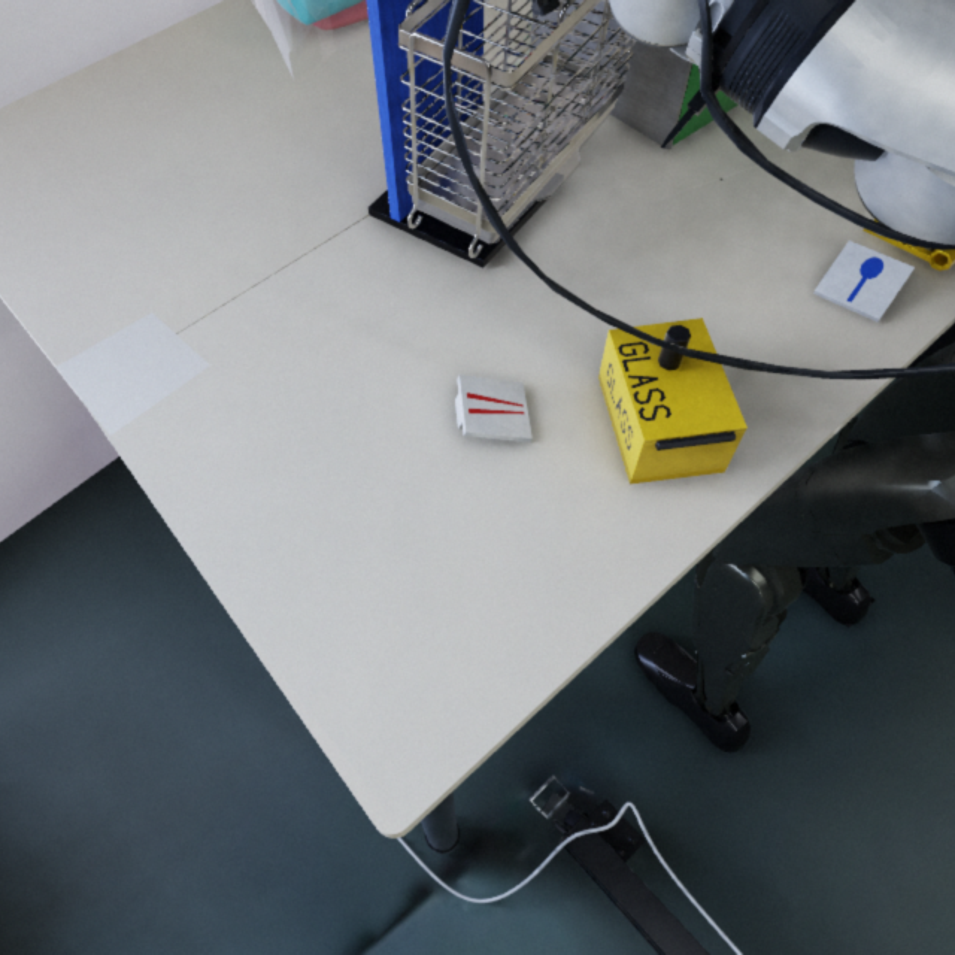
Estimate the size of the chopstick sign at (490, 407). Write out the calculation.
True size ~ 5.2 cm
Opposite edges: (455, 404), (528, 412)
Size in the image = sqrt((528 - 455)**2 + (412 - 404)**2) = 73 px
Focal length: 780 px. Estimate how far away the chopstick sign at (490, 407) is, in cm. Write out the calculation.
Depth = focal length * true size / size in the image = 780 * 5.2 / 73 = 55.6 cm
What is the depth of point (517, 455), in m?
0.544
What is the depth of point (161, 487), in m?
0.551
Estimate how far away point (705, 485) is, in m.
0.521
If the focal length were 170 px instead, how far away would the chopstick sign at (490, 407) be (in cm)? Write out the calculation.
Depth = focal length * true size / size in the image = 170 * 5.2 / 73 = 12.1 cm
